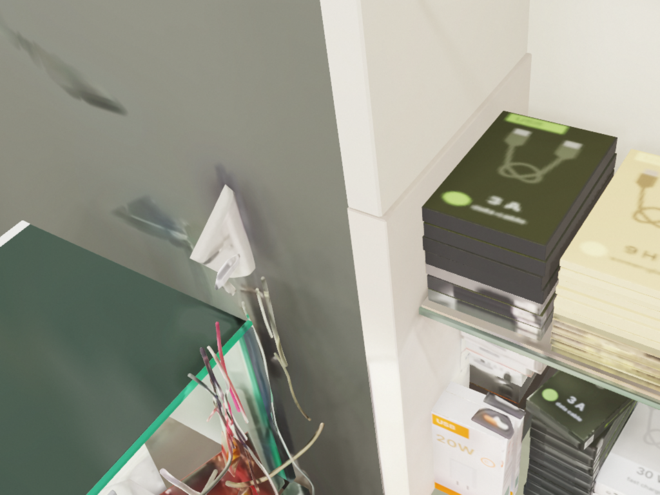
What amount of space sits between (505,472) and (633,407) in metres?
0.167

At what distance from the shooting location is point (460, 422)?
835mm

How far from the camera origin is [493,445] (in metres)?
0.827

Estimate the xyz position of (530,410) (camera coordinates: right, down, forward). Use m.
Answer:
(0.215, 0.174, 0.836)

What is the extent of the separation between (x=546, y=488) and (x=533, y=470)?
1.05 inches

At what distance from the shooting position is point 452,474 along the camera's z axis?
913mm

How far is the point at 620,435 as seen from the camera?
880 mm

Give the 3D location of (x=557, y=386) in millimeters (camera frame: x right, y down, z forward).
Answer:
(244, 149, 838)

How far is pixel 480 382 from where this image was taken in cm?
92.9

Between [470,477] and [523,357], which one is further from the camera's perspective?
[470,477]

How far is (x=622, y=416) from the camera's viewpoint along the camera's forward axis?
86.0 centimetres

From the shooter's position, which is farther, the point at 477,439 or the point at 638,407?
the point at 638,407

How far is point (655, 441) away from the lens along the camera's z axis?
2.850 feet

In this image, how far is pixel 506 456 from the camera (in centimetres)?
84.5

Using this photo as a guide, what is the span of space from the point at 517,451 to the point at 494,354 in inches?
4.42

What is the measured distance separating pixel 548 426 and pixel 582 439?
4.4 cm

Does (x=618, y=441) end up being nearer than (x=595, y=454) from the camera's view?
No
